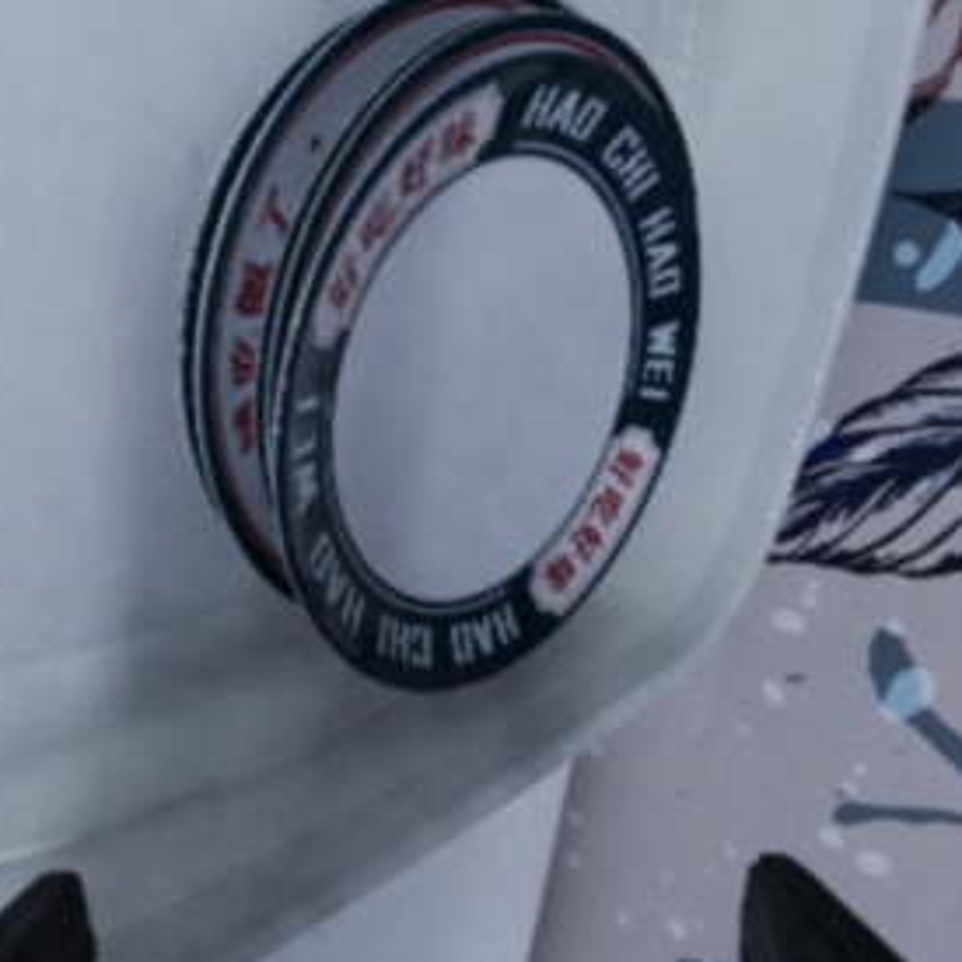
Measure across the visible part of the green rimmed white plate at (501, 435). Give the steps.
Real span ≈ 17.2 cm
Edge pixels: (381, 683), (590, 56)
Apparent span = √((590 - 381)² + (683 - 56)²) = 661 px
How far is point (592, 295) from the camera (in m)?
0.273
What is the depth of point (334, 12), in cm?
22.7
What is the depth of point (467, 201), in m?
0.218
